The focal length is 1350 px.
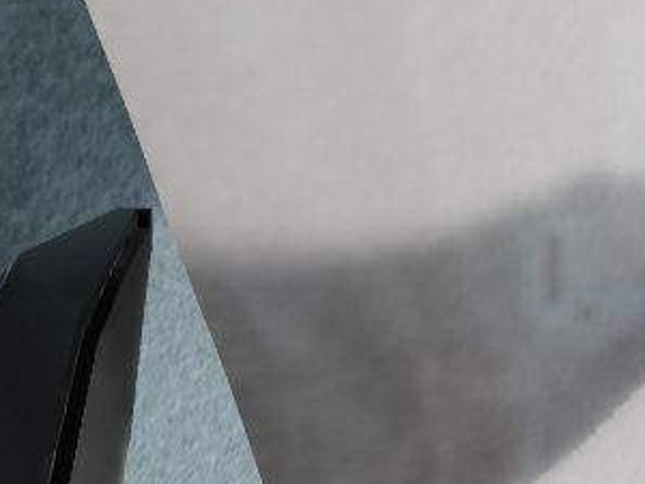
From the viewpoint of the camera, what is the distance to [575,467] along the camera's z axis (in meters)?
0.116

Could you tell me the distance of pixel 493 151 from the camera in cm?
8.5

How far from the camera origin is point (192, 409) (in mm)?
345

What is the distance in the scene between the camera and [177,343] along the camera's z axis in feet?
1.061

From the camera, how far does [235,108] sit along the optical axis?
71mm

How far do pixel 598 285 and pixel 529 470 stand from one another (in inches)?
0.70

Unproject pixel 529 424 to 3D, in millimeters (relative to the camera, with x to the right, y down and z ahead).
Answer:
(16, 14, 107)

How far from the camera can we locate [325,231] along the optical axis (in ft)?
0.267

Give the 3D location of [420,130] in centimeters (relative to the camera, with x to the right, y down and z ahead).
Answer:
(0.6, -0.7, 7.9)

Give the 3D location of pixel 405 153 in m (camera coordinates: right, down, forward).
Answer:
(0.005, -0.005, 0.080)

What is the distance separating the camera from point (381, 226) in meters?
0.083

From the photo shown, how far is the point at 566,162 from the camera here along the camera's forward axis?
0.304 feet

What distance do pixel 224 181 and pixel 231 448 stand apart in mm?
308

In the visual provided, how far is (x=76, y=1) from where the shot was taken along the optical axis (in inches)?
9.33
